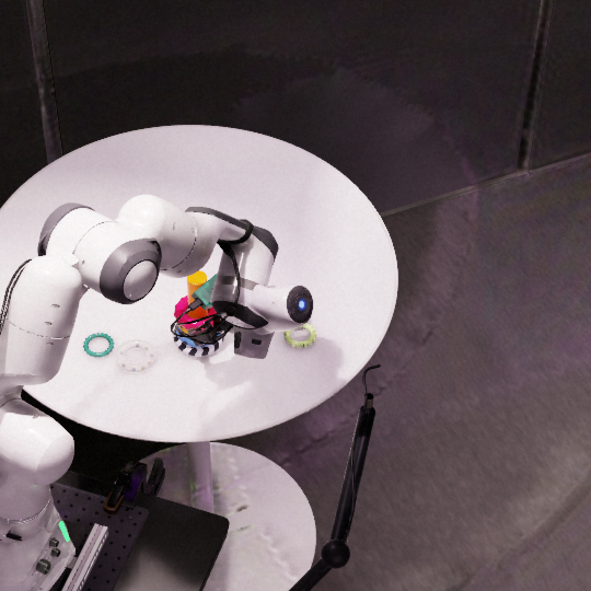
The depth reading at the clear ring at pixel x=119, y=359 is 2.99 m.
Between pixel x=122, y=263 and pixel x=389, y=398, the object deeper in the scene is pixel x=389, y=398.
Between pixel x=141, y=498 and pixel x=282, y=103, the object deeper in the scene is pixel x=282, y=103.
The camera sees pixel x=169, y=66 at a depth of 3.98 m.
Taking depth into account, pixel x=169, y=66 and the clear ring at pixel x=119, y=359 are 1.24 m apart.
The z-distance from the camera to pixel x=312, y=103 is 4.30 m.
